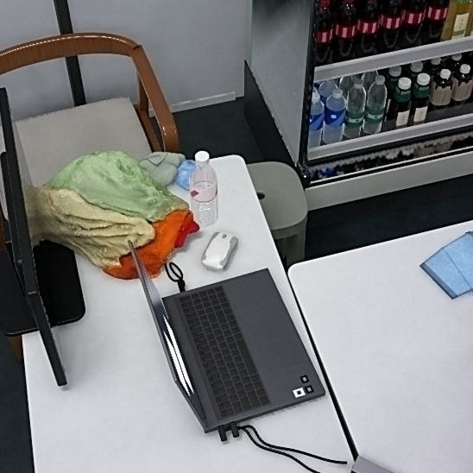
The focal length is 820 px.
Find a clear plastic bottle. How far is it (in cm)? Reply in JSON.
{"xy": [201, 173], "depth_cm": 182.7}
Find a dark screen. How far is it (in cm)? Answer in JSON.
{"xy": [22, 276], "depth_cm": 156.9}
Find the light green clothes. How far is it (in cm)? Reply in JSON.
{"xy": [116, 192], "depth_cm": 186.9}
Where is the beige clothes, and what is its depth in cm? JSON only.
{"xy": [74, 217], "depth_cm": 183.3}
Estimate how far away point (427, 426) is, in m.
1.600
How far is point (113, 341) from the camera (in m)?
1.755
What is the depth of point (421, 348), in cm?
171.5
